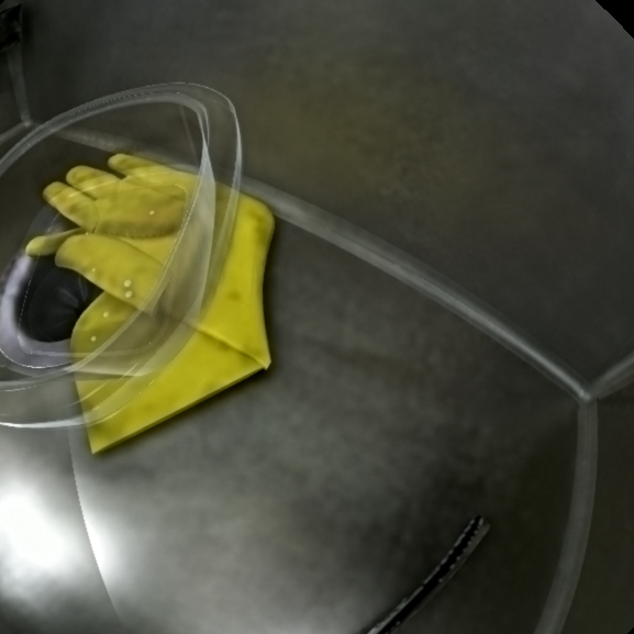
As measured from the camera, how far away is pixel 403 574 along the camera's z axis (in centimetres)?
9.2

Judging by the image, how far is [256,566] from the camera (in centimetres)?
8.7

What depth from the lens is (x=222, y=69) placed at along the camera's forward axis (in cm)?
13.5

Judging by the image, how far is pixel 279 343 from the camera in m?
0.147

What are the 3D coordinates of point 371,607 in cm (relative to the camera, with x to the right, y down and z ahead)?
(2.4, 11.5, 8.2)

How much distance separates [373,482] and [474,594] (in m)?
0.081

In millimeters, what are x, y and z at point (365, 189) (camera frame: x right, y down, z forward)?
(27, -71, 160)

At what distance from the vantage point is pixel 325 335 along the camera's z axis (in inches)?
6.07

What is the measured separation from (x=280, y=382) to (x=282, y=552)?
0.074m

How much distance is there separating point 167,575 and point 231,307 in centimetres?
12.2

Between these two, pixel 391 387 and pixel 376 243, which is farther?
pixel 376 243

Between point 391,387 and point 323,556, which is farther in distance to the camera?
point 391,387

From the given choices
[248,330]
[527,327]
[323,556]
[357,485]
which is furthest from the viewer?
[527,327]

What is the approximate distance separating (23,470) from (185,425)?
0.286ft

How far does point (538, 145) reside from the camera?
0.327 ft

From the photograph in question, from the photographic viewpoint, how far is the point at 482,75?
9.1cm

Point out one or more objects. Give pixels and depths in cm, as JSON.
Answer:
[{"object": "spoon", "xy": [466, 541], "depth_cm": 10.0}]

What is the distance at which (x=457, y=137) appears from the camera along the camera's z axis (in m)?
0.118
